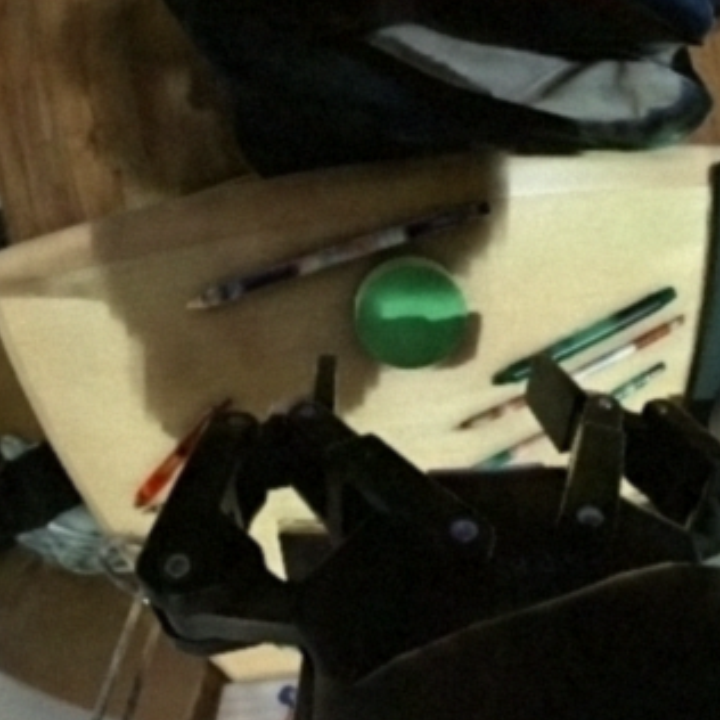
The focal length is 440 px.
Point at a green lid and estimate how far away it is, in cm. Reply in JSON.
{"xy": [420, 322], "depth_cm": 23.0}
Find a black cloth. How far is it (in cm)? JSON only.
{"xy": [42, 484], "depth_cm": 59.9}
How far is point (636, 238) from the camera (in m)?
0.23
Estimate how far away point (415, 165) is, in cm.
22.3
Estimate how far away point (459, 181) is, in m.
0.22
